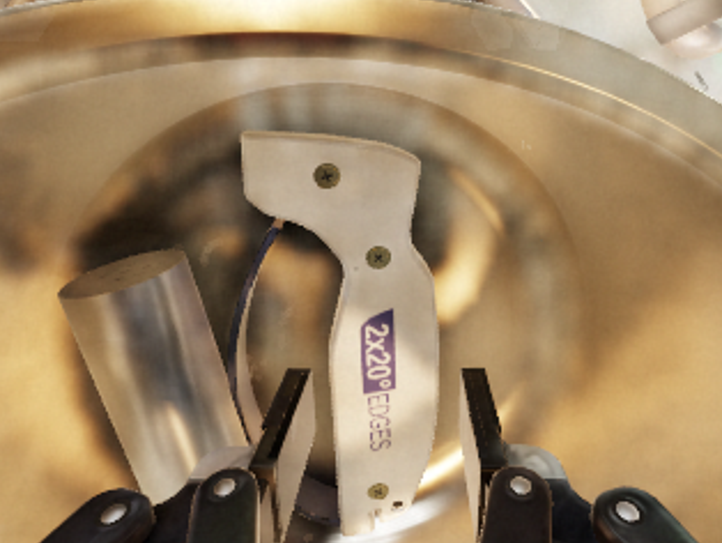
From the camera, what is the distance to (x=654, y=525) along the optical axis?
3.32 inches

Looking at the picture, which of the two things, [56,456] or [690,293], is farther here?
[56,456]

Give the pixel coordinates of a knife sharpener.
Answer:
(396, 380)

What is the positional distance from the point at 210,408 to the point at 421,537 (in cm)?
9.1

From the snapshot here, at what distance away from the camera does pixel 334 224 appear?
13.4 centimetres

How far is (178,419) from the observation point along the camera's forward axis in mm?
137

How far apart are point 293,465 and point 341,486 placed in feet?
0.17

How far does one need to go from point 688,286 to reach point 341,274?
0.10 metres

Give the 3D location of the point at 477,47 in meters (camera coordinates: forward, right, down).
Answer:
(0.038, 0.010, -0.019)

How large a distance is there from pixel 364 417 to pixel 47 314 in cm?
9.4

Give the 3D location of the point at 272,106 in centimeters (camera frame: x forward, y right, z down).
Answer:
(13.0, -2.4, -4.6)

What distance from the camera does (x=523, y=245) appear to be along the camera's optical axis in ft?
0.50

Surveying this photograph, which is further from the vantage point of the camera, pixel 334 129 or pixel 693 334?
pixel 334 129

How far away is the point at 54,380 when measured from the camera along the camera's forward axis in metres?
0.15

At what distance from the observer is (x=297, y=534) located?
18.3cm

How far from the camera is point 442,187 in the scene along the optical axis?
0.478 ft

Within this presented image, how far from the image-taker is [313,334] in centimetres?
16.4

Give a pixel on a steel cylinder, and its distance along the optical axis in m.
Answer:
[134, 341], 0.127 m

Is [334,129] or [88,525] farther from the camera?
[334,129]
